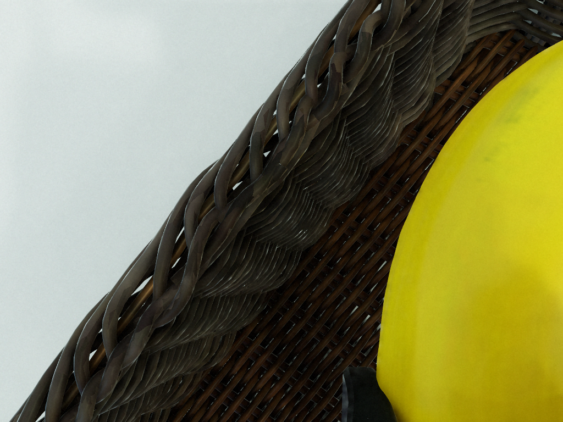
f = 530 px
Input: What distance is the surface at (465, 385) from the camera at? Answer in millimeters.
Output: 86 millimeters
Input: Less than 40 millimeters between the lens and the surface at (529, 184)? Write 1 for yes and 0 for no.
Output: 0
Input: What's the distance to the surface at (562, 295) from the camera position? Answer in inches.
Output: 3.4 inches
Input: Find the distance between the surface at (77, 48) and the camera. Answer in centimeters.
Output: 23.1 centimeters
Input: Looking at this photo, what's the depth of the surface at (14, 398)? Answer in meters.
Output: 0.227 meters
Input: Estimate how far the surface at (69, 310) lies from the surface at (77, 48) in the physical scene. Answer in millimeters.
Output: 114 millimeters
